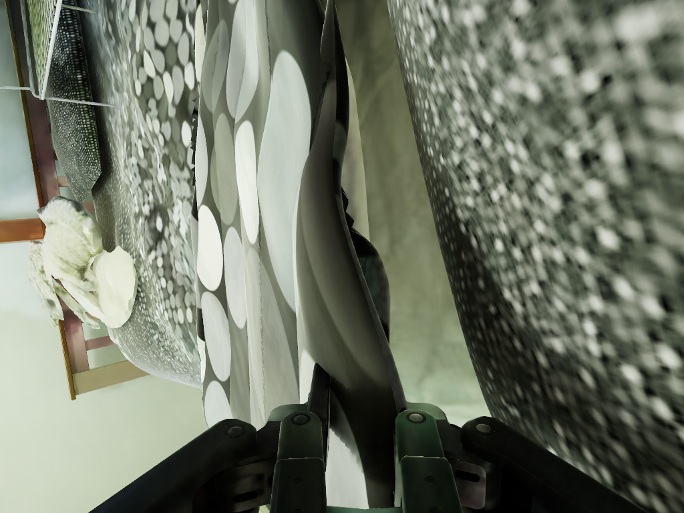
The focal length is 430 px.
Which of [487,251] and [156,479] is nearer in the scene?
[156,479]

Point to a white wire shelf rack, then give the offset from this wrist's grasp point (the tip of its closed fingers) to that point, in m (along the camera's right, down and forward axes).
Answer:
(35, 17), offset (-0.648, -0.552, 0.736)

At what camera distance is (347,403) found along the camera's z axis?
14.6 cm

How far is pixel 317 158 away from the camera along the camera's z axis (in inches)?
7.53

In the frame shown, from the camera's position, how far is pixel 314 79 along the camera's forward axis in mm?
200

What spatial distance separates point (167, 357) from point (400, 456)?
1.07 metres

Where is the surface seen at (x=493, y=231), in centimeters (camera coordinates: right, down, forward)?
(5.8, -1.0, 16.6)

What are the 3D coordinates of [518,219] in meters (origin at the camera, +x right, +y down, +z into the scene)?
(0.060, -0.013, 0.147)

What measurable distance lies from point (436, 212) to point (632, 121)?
14.1 cm

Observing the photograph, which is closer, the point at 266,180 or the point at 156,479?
the point at 156,479

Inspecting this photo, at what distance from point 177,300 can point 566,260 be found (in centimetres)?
83.4

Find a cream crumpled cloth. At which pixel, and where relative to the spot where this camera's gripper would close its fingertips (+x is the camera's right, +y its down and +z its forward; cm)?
(112, 279), offset (-61.3, 1.0, 97.5)

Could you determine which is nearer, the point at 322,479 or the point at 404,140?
the point at 322,479

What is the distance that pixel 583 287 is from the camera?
0.12 m

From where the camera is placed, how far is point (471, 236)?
0.19m

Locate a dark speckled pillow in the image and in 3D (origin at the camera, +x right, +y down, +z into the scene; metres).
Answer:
(79, 131), at (-0.723, -0.345, 1.192)

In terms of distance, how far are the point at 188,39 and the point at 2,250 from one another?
4.449ft

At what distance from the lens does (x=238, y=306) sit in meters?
0.40

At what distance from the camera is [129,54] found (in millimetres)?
887

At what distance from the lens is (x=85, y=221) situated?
1190 millimetres
